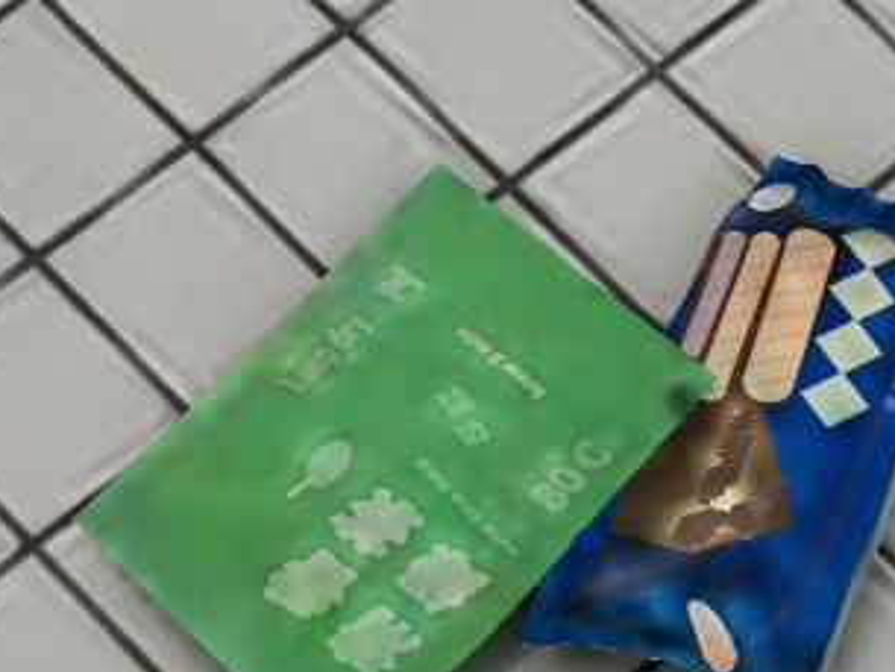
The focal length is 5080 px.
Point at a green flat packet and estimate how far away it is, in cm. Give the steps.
Position in the image: (424, 465)
Edges: (208, 649), (583, 274)
Apparent size = √((583 - 208)² + (649 - 274)²) = 530 px
Real size ≈ 9.7 cm
Distance from the camera = focal length × real size / apparent size = 5080 × 9.7 / 530 = 93.0 cm
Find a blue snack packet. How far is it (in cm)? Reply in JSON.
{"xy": [738, 544], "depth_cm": 89.4}
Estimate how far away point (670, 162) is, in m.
0.95
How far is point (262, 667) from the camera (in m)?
0.89
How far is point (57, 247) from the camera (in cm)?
94.4
